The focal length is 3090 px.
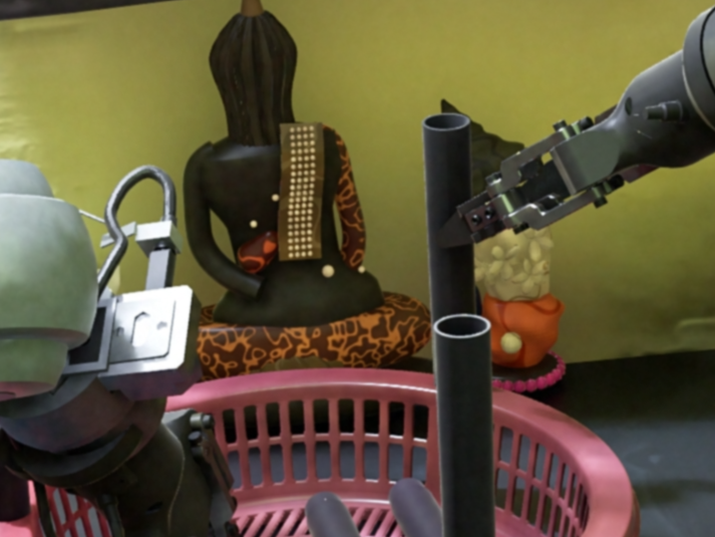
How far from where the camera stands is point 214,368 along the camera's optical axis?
1708 mm

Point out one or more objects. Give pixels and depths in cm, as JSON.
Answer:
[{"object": "dark tube", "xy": [474, 431], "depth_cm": 130.9}]

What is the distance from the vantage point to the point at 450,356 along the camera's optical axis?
4.251 feet

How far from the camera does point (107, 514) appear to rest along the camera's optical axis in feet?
4.49

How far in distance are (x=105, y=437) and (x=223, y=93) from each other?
0.37 metres

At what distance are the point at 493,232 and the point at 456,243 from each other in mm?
35

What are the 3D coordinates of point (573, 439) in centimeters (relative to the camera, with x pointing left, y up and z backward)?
(-10.6, -8.4, -152.5)

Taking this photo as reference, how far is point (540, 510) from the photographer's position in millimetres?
1544

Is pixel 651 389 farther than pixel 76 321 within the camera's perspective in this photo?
Yes

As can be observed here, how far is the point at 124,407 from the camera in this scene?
1327 millimetres

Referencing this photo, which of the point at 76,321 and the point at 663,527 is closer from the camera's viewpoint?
the point at 76,321

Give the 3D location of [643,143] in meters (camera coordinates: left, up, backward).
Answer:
(-0.132, 0.058, -1.428)

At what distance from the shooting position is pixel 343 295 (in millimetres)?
1705

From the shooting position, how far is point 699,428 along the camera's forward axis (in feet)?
5.54

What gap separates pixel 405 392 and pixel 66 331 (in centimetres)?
35.8

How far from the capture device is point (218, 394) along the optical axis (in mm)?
1592

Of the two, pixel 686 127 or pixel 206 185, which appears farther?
pixel 206 185

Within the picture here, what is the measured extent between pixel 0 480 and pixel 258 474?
0.23 meters
